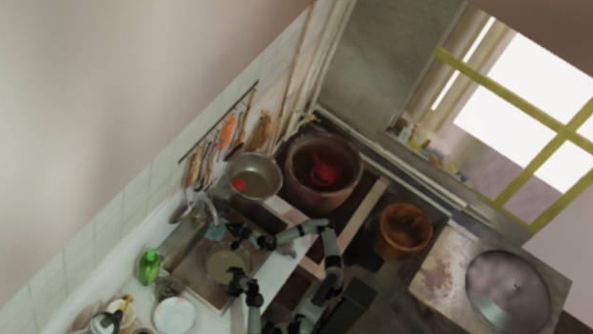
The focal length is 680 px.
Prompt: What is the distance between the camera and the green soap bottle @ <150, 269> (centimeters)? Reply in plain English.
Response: 302 cm from the camera.

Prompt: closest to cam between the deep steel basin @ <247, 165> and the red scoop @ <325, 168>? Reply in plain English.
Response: The closer one is the deep steel basin.

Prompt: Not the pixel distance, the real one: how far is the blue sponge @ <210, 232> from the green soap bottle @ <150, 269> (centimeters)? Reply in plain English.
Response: Somewhere around 42 cm.

